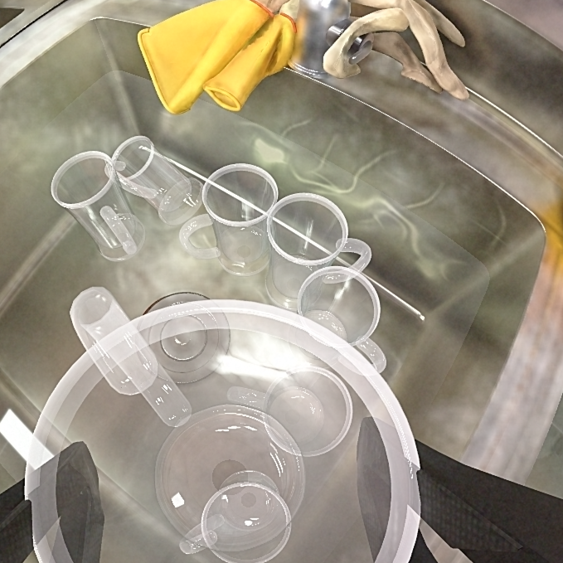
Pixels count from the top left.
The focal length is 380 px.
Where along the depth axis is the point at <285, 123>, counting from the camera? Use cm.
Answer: 35.3 centimetres
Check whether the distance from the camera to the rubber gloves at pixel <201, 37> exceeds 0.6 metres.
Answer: no
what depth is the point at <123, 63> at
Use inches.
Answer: 15.6 inches
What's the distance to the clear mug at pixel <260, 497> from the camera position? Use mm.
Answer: 148 millimetres
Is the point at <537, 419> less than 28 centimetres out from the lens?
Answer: yes
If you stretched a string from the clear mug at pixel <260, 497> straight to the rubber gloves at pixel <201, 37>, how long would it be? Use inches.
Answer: 13.5 inches
